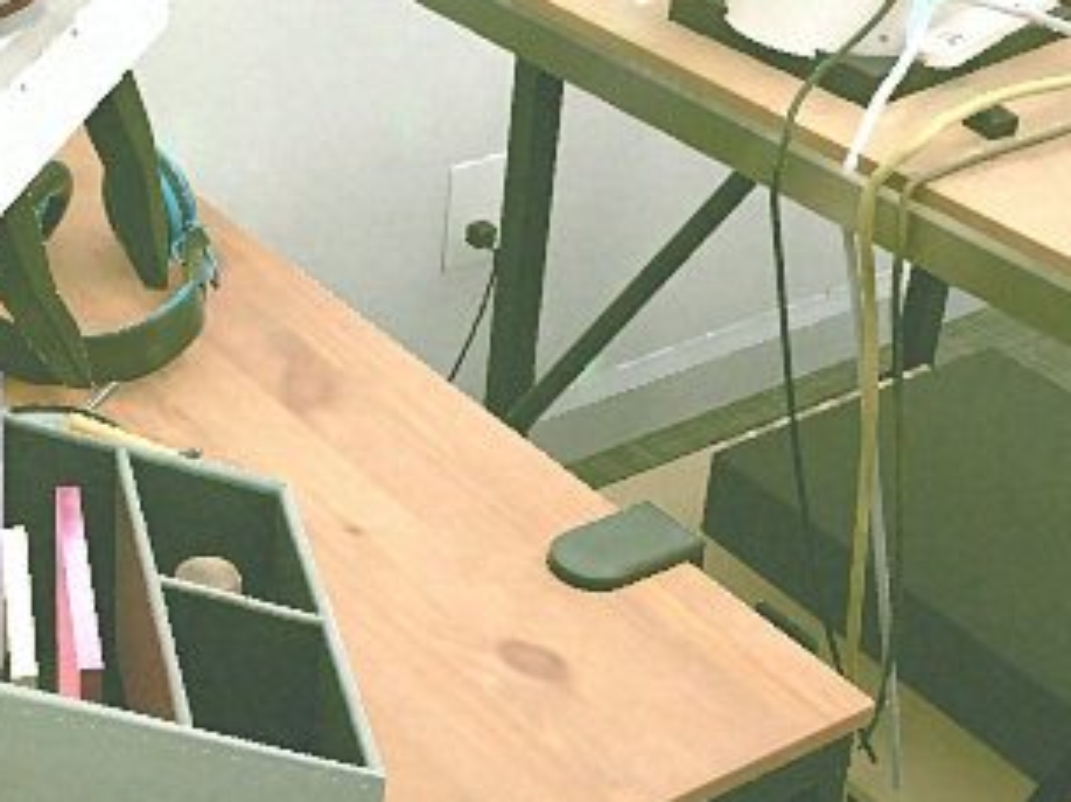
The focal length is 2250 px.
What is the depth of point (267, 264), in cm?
123.3
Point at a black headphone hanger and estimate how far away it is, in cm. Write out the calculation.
Location: (642, 537)
Endpoints: (546, 566), (692, 530)
Apparent size = √((692 - 546)² + (566 - 530)²) = 150 px
Physical size ≈ 7.1 cm
Depth = focal length · physical size / apparent size = 2250 · 7.1 / 150 = 106.5 cm
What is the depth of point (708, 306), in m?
2.46
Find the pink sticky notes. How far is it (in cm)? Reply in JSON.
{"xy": [75, 572], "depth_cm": 79.9}
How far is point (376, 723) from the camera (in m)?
0.91
